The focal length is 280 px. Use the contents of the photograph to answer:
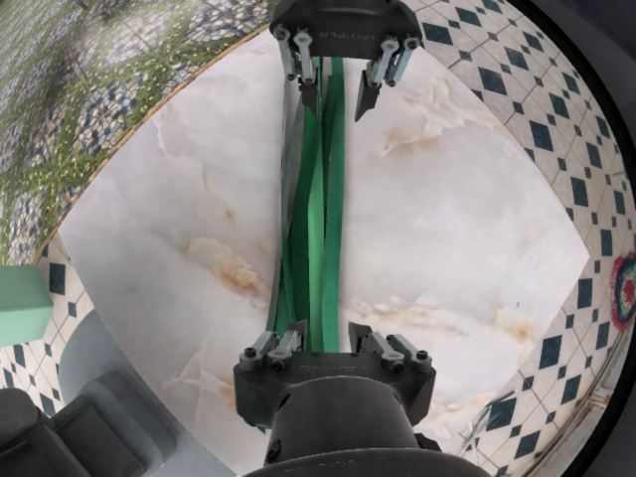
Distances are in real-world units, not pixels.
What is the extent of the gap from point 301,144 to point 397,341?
23.8 centimetres

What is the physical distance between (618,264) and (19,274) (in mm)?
2593

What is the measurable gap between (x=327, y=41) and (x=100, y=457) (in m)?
0.726

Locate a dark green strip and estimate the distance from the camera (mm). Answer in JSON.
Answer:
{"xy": [327, 112], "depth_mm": 301}

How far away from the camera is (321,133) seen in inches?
11.49

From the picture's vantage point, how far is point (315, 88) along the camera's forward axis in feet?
0.629

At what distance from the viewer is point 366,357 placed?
130mm

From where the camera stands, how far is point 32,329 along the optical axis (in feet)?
2.080

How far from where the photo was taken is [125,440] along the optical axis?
367 millimetres

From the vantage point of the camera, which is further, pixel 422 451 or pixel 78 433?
pixel 78 433

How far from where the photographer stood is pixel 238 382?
0.105 m

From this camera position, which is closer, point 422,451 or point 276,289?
point 422,451

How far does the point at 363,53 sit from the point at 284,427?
0.196 m

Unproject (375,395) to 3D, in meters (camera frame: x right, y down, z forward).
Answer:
(0.018, 0.049, 0.076)

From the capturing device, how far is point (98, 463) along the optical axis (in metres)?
0.292

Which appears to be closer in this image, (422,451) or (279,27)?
(422,451)

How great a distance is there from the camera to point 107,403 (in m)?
0.375

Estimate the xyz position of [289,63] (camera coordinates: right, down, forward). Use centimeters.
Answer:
(-1.8, -11.4, 15.4)

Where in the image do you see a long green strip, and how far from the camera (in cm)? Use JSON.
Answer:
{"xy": [333, 252], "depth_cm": 28.2}
